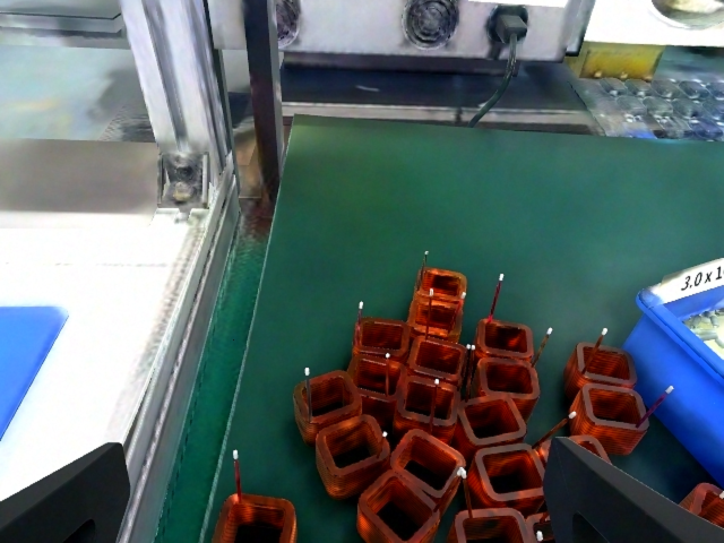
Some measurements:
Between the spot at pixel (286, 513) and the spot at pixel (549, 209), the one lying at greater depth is the spot at pixel (549, 209).
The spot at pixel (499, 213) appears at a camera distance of sixteen inches.
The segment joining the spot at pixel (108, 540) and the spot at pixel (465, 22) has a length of twenty-three inches.
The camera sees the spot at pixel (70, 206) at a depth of sixteen inches.
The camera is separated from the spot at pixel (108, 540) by four inches.
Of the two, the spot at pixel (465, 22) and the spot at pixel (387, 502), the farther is the spot at pixel (465, 22).
